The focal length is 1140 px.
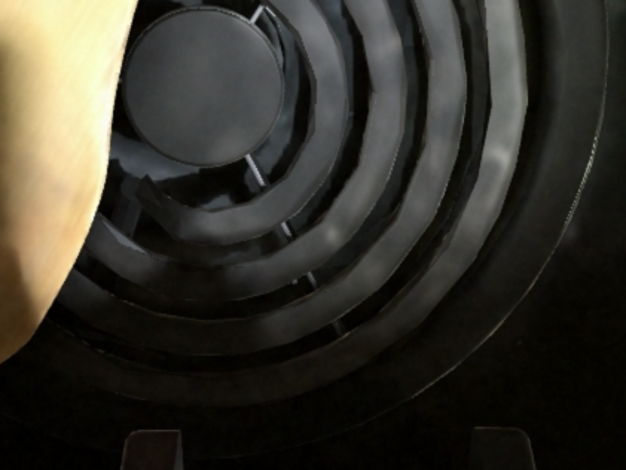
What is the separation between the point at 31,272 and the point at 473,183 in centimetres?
10.1

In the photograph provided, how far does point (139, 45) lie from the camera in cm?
24.7

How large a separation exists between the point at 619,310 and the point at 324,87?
9.6cm

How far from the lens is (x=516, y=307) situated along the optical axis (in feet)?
0.926

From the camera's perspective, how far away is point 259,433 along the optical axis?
0.283 m

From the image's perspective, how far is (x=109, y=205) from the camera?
0.967 ft

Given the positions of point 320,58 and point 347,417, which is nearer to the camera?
point 320,58

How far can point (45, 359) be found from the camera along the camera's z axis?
26.5 centimetres

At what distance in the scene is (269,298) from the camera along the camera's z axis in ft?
0.976

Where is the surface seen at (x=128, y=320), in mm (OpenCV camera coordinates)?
(-43, 20, 263)

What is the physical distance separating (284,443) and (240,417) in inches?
0.55

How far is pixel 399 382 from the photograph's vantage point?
0.282m

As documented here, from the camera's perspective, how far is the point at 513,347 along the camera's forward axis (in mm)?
286

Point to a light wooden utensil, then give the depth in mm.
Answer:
(0,73), 236 mm

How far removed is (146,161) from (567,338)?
11.6cm

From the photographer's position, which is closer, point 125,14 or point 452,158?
point 125,14

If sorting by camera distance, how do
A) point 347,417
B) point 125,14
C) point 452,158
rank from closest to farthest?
point 125,14
point 452,158
point 347,417

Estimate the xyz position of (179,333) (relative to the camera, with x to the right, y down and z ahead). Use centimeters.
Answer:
(-3.1, 2.3, 26.5)
